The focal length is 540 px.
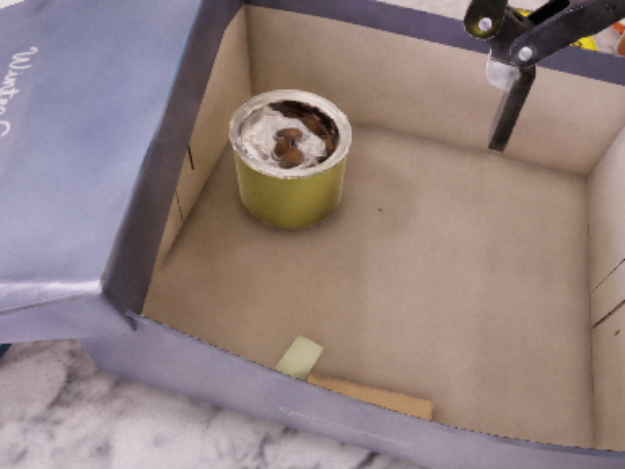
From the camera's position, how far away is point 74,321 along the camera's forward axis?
23.8cm

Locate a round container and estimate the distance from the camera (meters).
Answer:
(259, 192), 0.376 meters

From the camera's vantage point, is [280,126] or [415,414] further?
[280,126]

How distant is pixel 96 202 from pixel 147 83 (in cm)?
8.7

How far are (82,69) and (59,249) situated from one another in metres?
0.153

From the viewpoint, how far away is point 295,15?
0.410 metres

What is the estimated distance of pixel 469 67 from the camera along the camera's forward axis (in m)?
0.401

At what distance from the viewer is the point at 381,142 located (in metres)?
0.461

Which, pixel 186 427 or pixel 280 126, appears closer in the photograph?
pixel 186 427

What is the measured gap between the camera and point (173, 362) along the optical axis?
271 millimetres

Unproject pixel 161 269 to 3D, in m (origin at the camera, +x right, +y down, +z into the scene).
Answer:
(-0.104, 0.024, 0.377)

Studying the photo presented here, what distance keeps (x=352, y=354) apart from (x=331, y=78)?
229mm

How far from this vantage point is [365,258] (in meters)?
0.391

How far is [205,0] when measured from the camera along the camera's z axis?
0.345m

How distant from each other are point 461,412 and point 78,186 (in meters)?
0.252

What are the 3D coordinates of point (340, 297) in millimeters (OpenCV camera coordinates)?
(20, 43, 371)

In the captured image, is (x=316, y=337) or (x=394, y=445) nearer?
(x=394, y=445)

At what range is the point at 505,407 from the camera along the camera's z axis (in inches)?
13.00
